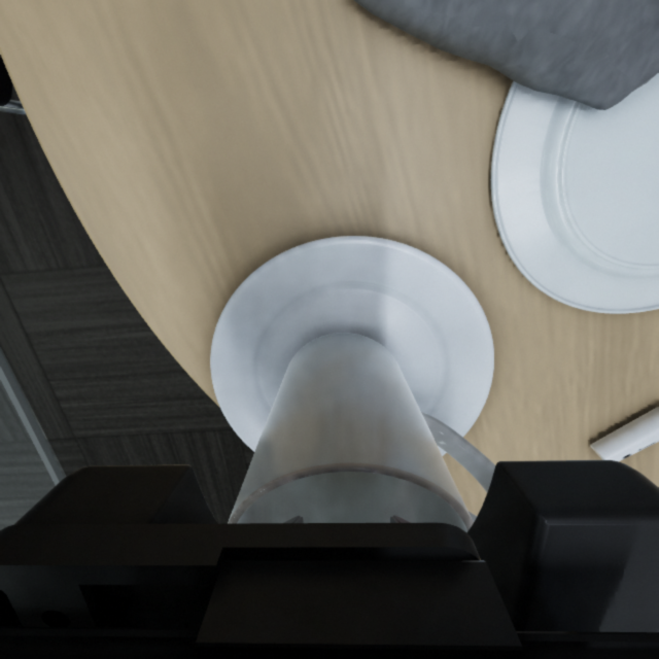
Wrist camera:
Figure out whether the white black marker near (623, 445) or pixel (643, 46) is nearer the camera. Answer in a sentence. I'd say pixel (643, 46).
Figure out whether pixel (109, 25) or pixel (137, 295) is nearer the camera. Answer in a sentence. I'd say pixel (109, 25).
Figure out whether pixel (157, 198) or pixel (384, 4) is nearer the camera. Answer in a sentence. I'd say pixel (384, 4).
Figure out whether pixel (266, 487) or pixel (257, 237) is nearer the camera. Answer in a sentence. I'd say pixel (266, 487).
